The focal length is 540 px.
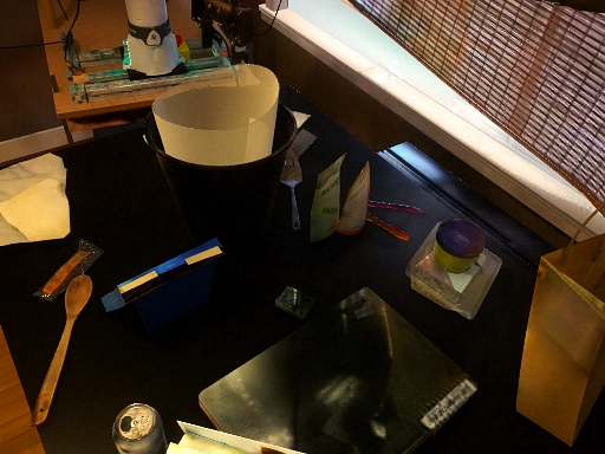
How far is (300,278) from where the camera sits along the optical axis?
1.106 metres

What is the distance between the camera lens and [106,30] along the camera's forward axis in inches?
76.34

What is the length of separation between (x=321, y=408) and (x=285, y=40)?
2.256 meters

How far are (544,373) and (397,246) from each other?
419mm

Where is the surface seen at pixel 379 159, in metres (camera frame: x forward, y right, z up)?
(1.429, 0.203, 0.178)

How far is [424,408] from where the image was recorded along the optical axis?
2.888 feet

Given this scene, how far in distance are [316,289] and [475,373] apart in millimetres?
334

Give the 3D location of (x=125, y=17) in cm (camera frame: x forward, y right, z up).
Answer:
(202.9, -65.9, 78.2)

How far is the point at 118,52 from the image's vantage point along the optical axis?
1737 millimetres

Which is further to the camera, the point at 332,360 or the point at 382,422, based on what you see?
the point at 332,360

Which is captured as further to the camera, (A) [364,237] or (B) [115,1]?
(B) [115,1]

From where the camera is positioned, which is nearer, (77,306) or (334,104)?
(77,306)

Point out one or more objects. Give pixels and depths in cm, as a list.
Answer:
- brown paper bag [570,349]: 80.9 cm
- blue box [182,289]: 95.7 cm

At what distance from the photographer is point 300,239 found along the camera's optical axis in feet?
3.903

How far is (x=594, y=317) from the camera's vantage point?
75.6 cm

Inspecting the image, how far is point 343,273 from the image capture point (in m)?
1.122

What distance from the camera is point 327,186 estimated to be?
1.102 metres

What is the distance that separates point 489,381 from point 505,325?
0.137 meters
